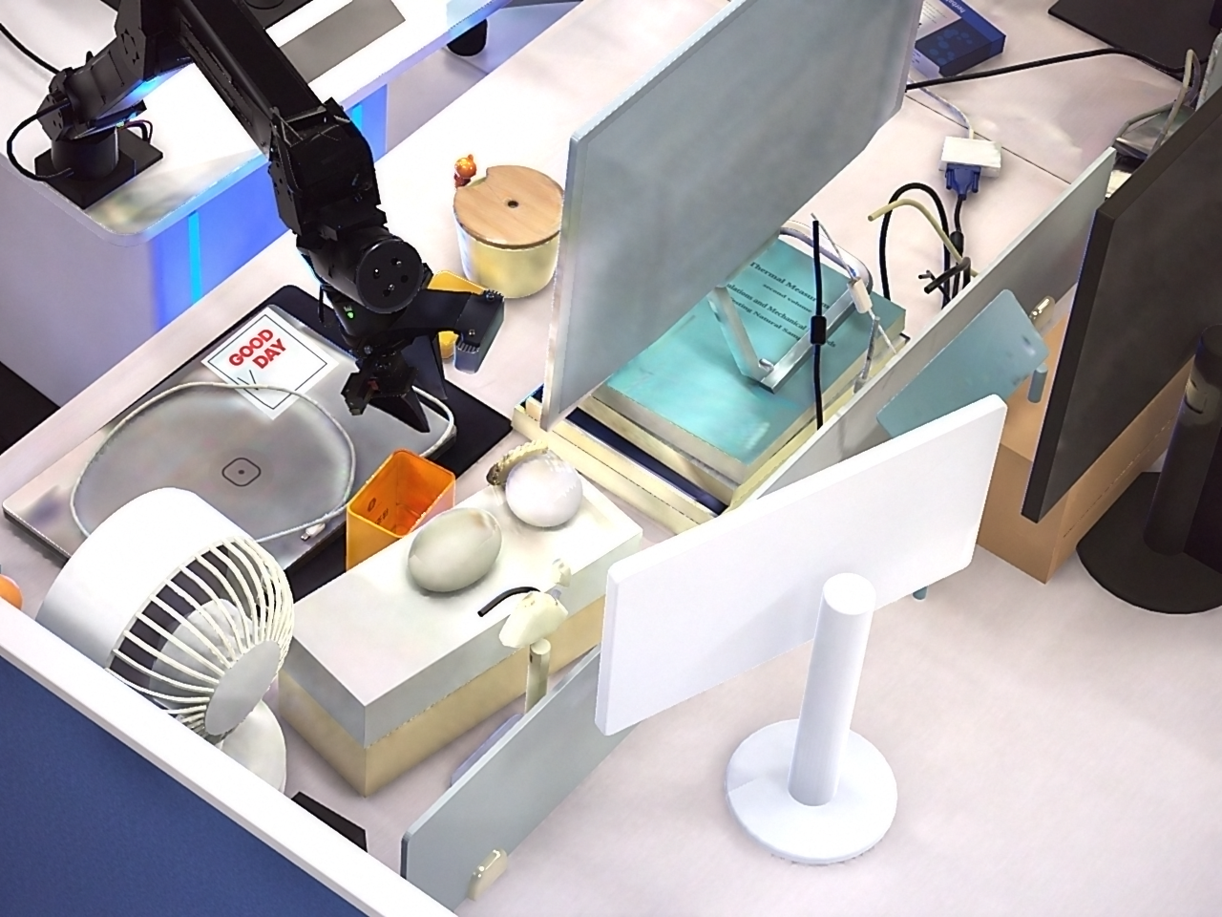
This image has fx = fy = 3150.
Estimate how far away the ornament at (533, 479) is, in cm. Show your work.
Real size ≈ 7.3 cm
Edges: (507, 453), (570, 517)
Size in pixels = √((570 - 507)² + (517 - 453)²) = 90 px
Distance from the camera = focal length · real size / size in pixels = 3150 · 7.3 / 90 = 255.5 cm
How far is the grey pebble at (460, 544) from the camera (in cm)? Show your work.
Real size ≈ 8.4 cm
Edges: (412, 577), (497, 520)
Size in pixels = √((497 - 412)² + (577 - 520)²) = 102 px
Distance from the camera = focal length · real size / size in pixels = 3150 · 8.4 / 102 = 259.4 cm
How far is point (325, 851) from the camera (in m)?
2.120
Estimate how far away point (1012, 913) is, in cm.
248.8
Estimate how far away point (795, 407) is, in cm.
270.9
